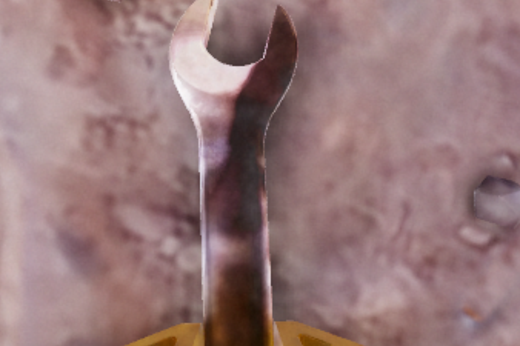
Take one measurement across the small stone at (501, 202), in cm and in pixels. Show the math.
Real size ≈ 1.1 cm
Edge pixels: (495, 223), (508, 180)
Size in the image = √((508 − 495)² + (223 − 180)²) = 45 px
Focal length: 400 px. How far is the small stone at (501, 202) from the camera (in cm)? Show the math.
Distance = focal length × real size ÷ size in the image = 400 × 1.1 ÷ 45 = 9.8 cm
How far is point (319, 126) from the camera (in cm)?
10.0
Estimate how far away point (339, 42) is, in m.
0.10
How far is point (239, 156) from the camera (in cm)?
8.9
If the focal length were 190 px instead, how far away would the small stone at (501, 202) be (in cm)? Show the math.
Distance = focal length × real size ÷ size in the image = 190 × 1.1 ÷ 45 = 4.6 cm
